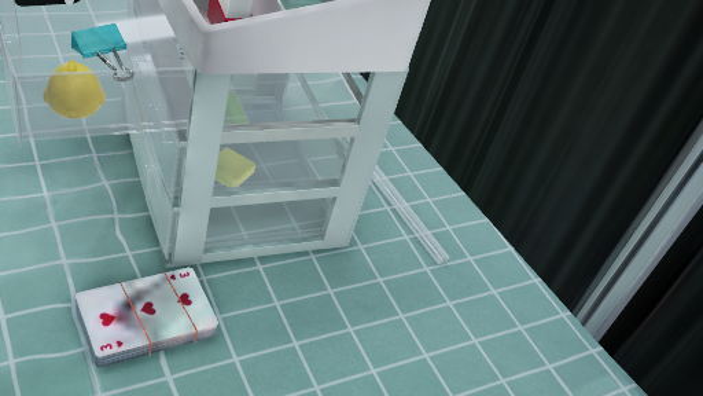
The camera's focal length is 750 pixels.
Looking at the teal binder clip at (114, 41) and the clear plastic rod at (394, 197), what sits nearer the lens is the teal binder clip.
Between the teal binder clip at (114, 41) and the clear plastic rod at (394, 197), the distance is 10.9 inches.
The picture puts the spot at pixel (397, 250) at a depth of 25.1 inches.
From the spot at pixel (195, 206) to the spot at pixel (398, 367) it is 7.4 inches.
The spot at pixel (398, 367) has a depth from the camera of 21.6 inches.
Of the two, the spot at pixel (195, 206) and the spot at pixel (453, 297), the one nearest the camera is the spot at pixel (195, 206).
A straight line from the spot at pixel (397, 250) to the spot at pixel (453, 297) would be 2.5 inches long.
